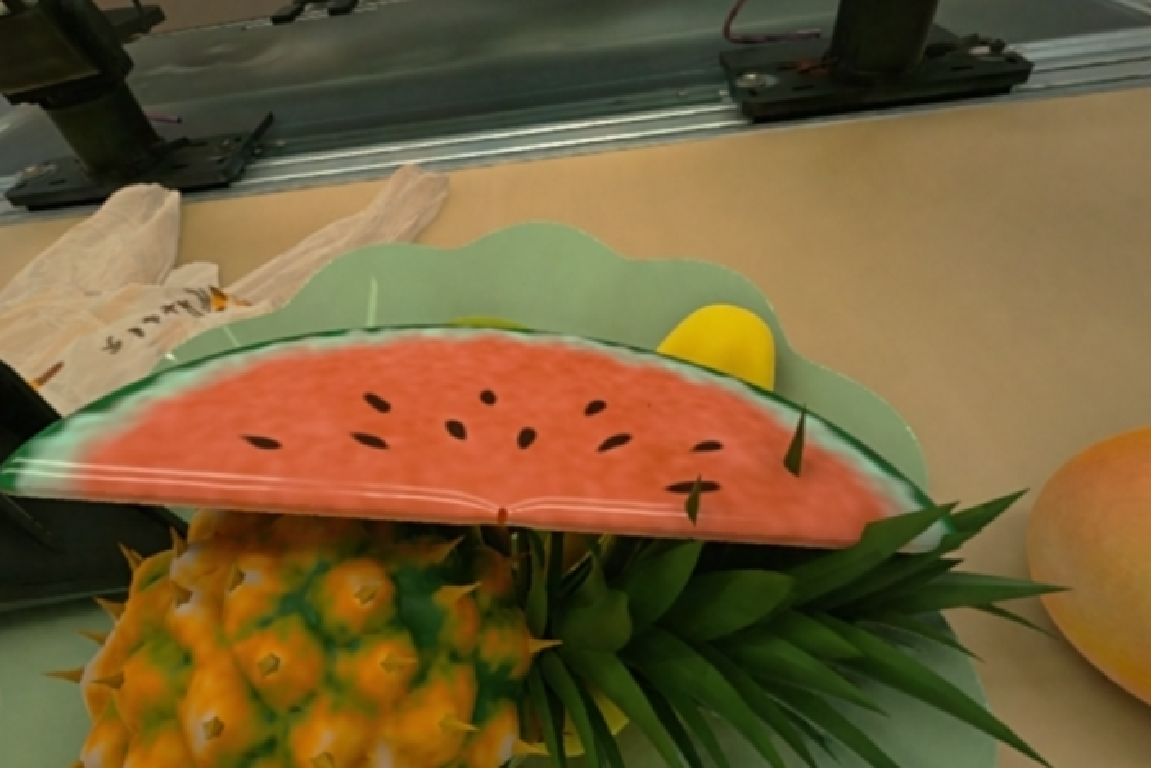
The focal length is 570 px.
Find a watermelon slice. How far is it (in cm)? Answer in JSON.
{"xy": [326, 447], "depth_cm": 9.7}
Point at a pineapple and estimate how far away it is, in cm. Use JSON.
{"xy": [213, 719], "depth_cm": 8.5}
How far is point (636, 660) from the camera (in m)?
0.114
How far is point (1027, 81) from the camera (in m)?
0.410
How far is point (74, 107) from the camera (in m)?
0.431
